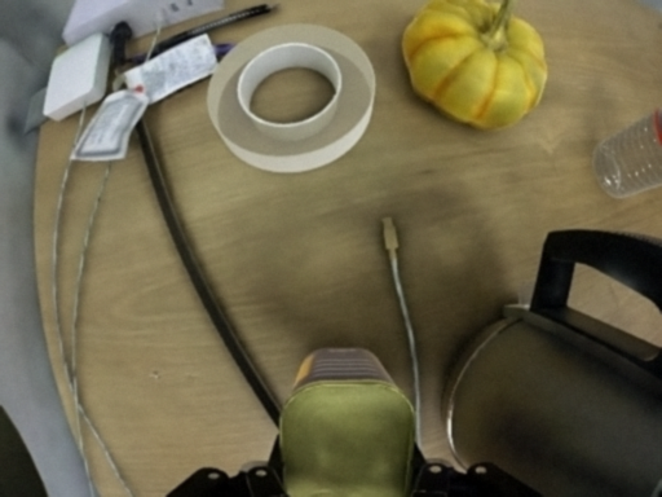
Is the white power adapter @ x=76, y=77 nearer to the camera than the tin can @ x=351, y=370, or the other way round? Going with the tin can.
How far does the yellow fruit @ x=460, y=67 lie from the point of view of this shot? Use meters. It's 0.189 m away.
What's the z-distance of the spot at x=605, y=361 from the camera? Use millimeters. Estimated at 112 mm.
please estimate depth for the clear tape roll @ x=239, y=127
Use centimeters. Approximately 21.6 cm.
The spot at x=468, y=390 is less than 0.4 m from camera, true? yes
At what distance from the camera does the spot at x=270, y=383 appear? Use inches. The camera is 9.0 in from the spot at x=270, y=383.
